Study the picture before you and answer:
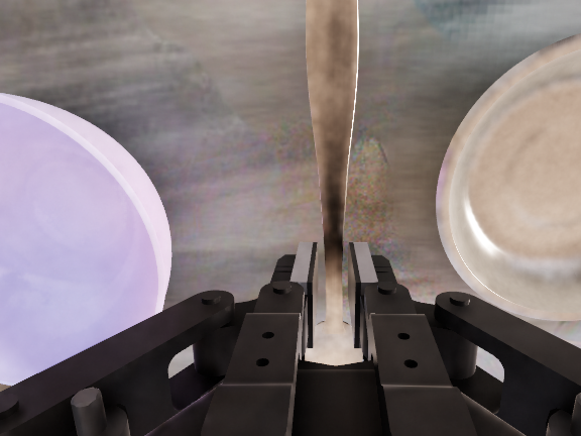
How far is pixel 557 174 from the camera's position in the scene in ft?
0.733

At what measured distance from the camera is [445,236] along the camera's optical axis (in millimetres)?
211

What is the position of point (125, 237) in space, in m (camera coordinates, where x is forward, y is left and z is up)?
(0.261, 0.096, -0.012)

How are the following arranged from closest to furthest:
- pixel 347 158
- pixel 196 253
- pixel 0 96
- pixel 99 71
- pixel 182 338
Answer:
pixel 182 338 → pixel 347 158 → pixel 0 96 → pixel 99 71 → pixel 196 253

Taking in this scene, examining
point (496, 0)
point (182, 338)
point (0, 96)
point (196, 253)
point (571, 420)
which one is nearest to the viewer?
point (571, 420)

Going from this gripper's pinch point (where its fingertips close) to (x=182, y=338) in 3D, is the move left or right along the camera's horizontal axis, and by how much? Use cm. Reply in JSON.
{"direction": "left", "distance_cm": 4.0}

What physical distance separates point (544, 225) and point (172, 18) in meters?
0.228

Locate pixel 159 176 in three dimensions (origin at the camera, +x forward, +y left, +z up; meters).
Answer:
(0.252, 0.074, 0.024)

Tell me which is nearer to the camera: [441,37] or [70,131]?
[70,131]

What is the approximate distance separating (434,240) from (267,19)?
5.94 inches

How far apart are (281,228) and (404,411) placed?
7.72 inches

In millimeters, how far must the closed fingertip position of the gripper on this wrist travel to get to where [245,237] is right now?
114

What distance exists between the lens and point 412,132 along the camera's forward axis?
226 mm

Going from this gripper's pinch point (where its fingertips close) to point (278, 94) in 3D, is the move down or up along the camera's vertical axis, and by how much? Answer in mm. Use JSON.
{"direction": "up", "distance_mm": 85}

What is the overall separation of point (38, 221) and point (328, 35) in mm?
211

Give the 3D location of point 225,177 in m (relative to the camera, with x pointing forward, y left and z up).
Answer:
(0.248, 0.036, 0.023)

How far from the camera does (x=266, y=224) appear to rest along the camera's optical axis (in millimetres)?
256

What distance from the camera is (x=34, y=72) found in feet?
0.777

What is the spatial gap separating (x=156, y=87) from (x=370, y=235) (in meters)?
0.143

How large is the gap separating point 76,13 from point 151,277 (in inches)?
5.53

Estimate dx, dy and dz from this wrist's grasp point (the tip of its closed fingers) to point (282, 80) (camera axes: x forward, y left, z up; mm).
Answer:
(68, 19, 92)

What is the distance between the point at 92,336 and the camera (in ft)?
0.822

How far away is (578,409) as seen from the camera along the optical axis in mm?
73

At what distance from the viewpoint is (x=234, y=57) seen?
0.222 meters

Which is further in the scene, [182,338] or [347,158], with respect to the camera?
[347,158]

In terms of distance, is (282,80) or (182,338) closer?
(182,338)

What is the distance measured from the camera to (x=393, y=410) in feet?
0.206
